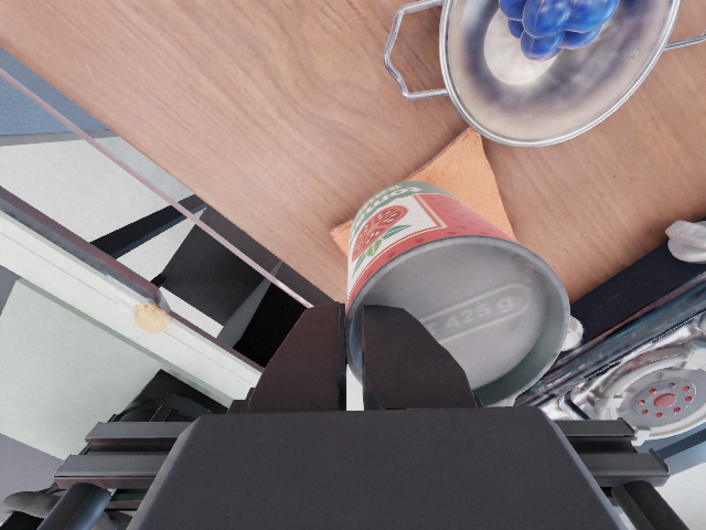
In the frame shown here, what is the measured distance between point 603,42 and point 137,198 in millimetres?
1072

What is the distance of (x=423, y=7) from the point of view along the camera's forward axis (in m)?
0.13

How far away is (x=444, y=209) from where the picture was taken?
0.10 m

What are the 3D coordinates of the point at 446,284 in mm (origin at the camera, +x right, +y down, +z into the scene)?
(27, 6, 89)

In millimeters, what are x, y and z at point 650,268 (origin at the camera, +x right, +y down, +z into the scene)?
(190, 2, 193)

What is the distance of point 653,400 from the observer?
20.1cm

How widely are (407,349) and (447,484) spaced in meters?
0.04

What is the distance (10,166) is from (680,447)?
1443mm

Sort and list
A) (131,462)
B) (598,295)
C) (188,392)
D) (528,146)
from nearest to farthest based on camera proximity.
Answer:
(131,462) < (528,146) < (598,295) < (188,392)

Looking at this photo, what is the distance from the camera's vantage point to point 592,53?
15.1 cm

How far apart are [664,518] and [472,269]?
0.06 m

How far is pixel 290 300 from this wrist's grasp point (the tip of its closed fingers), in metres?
0.54

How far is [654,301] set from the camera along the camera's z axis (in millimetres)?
179

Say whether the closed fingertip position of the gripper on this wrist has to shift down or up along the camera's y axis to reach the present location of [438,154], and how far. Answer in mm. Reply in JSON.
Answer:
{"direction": "up", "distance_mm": 83}

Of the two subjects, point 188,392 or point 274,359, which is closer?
point 274,359

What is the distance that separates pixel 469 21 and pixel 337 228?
0.13 m

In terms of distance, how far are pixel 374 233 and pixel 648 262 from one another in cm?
20.6

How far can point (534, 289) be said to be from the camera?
0.295 feet

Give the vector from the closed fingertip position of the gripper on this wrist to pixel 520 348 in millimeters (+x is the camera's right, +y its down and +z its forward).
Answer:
(54, 8, 5)

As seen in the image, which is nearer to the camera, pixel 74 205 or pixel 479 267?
pixel 479 267

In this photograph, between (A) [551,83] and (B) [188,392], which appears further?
(B) [188,392]

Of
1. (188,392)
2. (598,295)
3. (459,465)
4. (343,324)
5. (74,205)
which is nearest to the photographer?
(459,465)

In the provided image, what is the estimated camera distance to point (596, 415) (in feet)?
0.70

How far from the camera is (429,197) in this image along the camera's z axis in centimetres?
11.6

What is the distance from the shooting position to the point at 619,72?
143 millimetres

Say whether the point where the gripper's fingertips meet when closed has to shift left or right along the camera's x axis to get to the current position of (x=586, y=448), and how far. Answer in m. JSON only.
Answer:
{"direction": "right", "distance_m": 0.041}

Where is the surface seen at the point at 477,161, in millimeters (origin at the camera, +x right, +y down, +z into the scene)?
(72, -60, 175)
